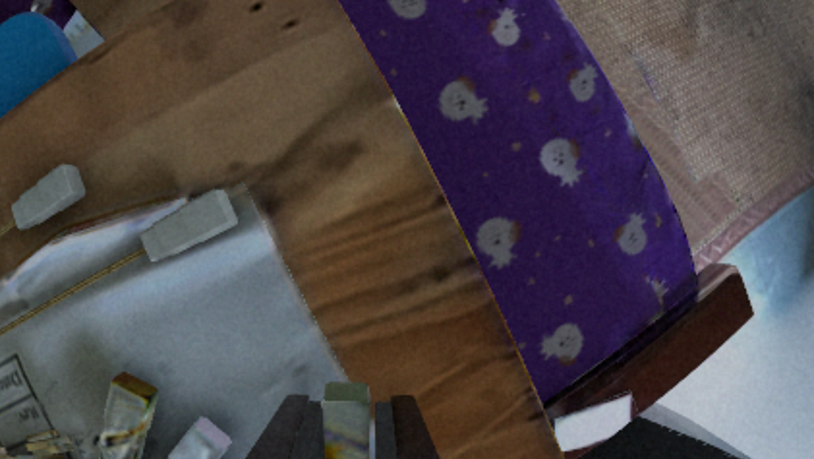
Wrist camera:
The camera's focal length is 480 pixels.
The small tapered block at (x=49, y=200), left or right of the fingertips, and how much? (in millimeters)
98 millimeters left, approximately.

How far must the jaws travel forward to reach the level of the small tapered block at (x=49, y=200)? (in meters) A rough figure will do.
0.04 meters along the approach axis.

